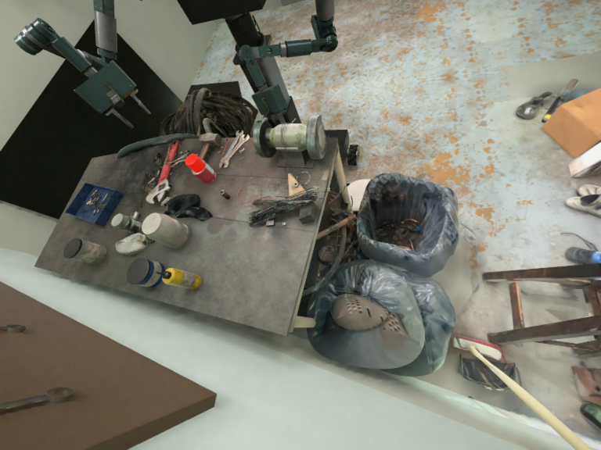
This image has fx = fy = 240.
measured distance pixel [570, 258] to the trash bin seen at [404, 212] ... 922 mm
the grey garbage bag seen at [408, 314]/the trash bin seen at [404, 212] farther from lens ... the trash bin
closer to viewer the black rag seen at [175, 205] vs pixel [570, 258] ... the black rag seen at [175, 205]
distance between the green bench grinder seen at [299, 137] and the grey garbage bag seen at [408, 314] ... 808 mm
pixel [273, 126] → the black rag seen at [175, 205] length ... 707 mm
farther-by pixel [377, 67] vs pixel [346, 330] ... 1347 mm
